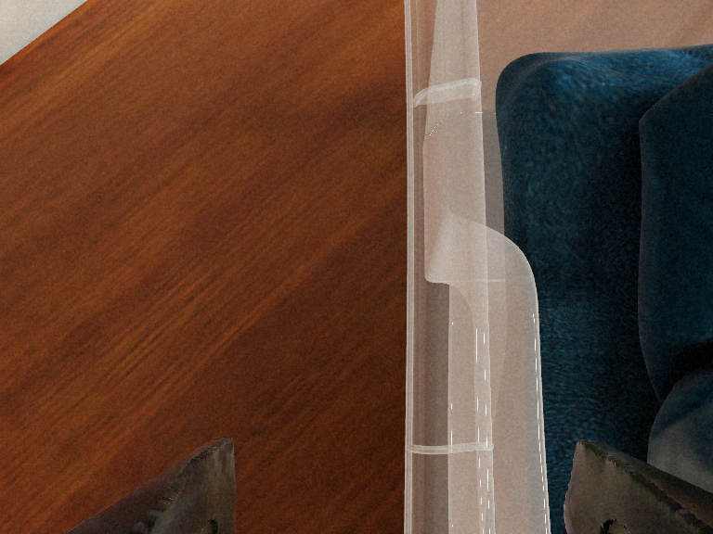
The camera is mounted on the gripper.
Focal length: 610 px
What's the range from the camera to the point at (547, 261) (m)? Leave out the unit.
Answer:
0.157
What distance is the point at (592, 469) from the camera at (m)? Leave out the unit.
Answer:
0.089
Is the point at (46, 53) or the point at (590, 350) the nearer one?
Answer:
point at (590, 350)
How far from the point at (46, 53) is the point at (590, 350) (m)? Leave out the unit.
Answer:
0.227
